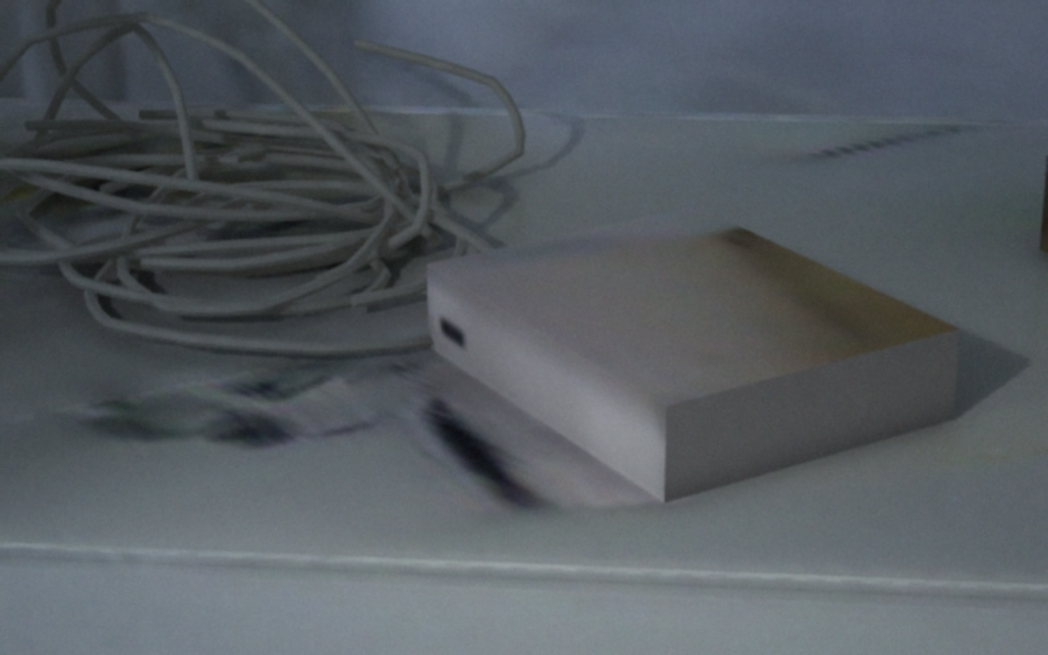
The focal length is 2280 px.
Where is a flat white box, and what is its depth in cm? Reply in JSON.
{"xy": [618, 317], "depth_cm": 61.8}
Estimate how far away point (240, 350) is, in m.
0.66
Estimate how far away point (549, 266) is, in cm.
65.5
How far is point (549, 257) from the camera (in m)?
0.66
